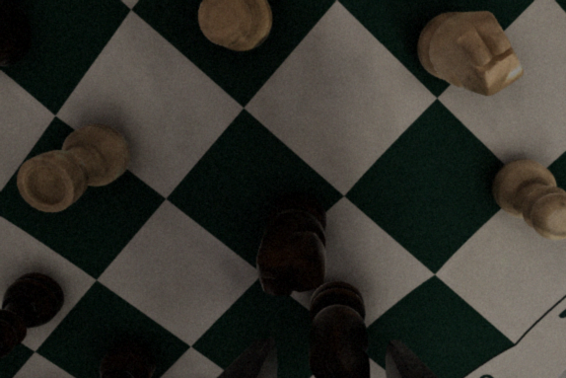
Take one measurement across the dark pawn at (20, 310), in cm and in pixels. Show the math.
Real size: about 1.4 cm
Edges: (5, 291), (34, 327)
Size in pixels = sqrt((34 - 5)^2 + (327 - 291)^2) = 46 px
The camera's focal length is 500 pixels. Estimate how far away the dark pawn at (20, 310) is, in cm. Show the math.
Depth = focal length * real size / size in pixels = 500 * 1.4 / 46 = 15.2 cm
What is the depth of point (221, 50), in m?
0.131
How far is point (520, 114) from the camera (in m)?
0.137
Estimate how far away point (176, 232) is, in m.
0.151
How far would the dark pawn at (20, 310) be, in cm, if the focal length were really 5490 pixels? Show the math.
Depth = focal length * real size / size in pixels = 5490 * 1.4 / 46 = 167.1 cm
